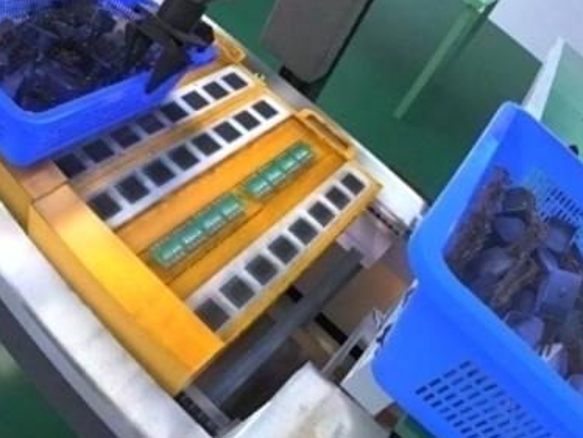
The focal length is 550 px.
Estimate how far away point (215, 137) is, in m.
0.94
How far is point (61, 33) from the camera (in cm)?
80.8
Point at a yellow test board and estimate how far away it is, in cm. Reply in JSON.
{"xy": [176, 265], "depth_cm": 75.7}
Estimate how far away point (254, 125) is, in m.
0.99
